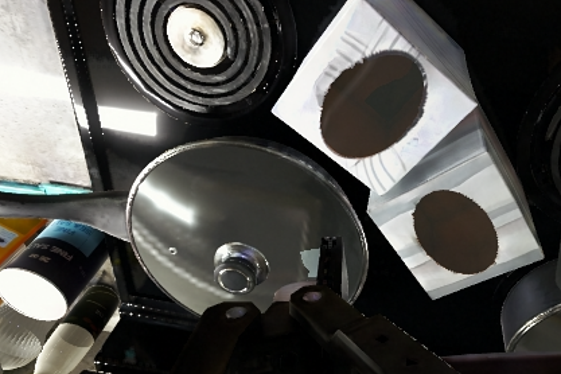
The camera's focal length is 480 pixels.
| nearer jaws the surface at 246,277 vs the white tissue dispenser at 376,50 | white tissue dispenser at 376,50 |
